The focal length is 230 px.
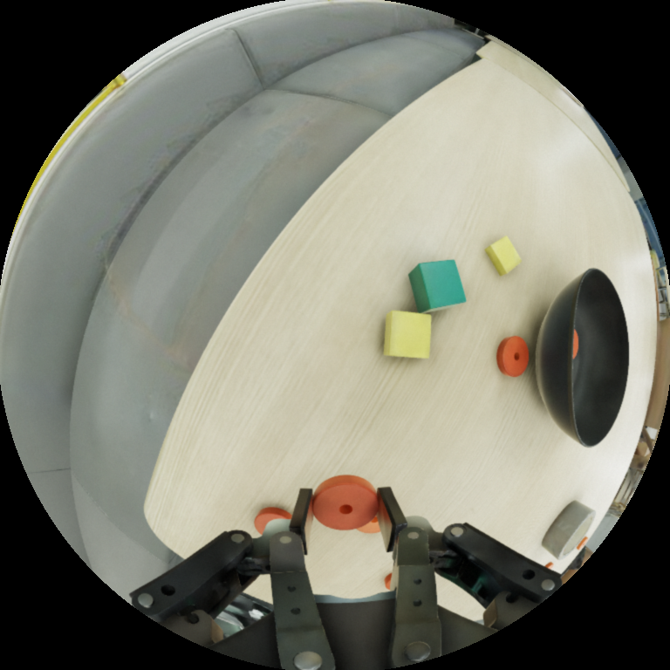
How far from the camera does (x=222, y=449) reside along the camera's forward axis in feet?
0.534

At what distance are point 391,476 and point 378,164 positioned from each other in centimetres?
28.5

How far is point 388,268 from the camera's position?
6.93 inches

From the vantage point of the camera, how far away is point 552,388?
0.128m

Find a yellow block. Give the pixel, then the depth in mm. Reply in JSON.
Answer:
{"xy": [402, 325], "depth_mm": 156}

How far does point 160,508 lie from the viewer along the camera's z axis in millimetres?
154

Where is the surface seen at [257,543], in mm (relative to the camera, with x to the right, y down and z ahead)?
(-32, 87, 66)

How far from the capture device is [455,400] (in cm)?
16.9

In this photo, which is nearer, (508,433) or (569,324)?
(569,324)

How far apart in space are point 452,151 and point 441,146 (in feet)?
0.045

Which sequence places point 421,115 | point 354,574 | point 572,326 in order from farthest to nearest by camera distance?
point 421,115, point 354,574, point 572,326

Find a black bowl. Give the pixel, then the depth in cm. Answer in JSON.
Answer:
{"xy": [585, 411], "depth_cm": 14.5}

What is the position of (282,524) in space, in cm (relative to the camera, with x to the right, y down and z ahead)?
(-2.4, 8.7, 8.1)

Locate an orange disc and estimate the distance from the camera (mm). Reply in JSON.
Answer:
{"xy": [510, 353], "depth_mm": 163}

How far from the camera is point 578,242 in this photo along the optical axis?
0.188 metres

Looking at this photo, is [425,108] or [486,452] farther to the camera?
[425,108]

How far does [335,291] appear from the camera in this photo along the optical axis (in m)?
0.174

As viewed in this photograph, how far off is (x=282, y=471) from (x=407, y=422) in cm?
10.8

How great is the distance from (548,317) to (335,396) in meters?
0.201

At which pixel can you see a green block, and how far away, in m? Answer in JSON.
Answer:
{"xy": [444, 283], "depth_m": 0.150}

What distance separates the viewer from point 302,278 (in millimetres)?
174
